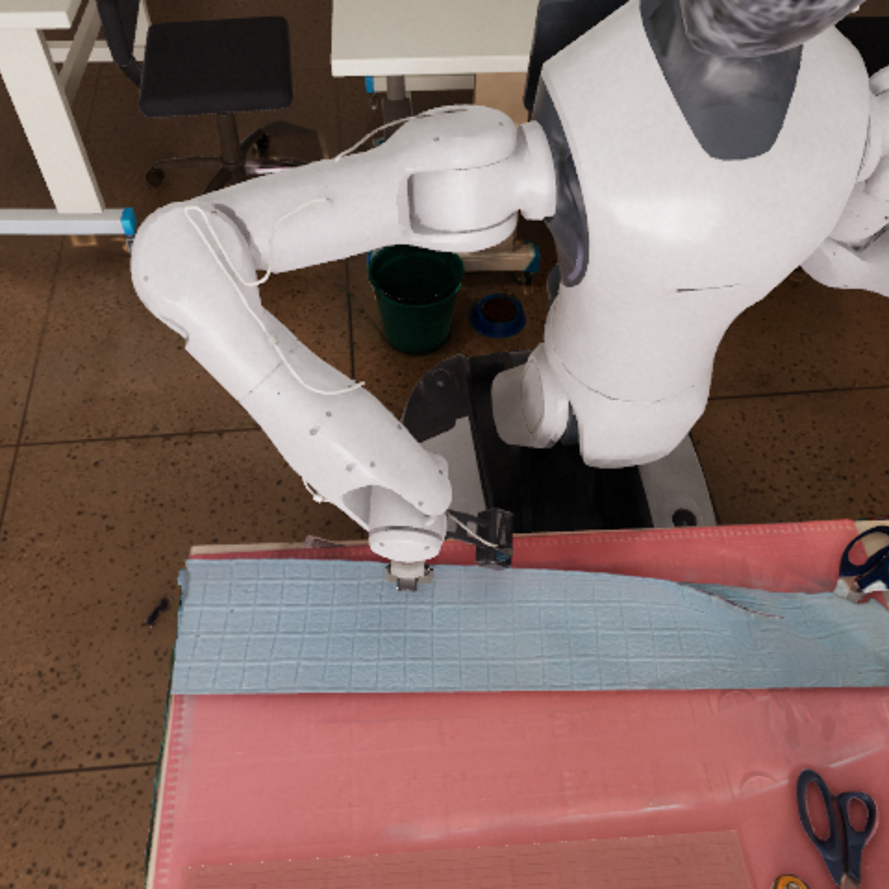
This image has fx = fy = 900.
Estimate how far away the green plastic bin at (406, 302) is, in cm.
241.5
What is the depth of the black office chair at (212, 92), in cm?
231.2
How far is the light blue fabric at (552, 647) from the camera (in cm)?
114.3
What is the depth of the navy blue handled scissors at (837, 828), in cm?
96.2
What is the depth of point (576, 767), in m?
1.02
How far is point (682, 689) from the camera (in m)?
1.08
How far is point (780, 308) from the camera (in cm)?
254.8
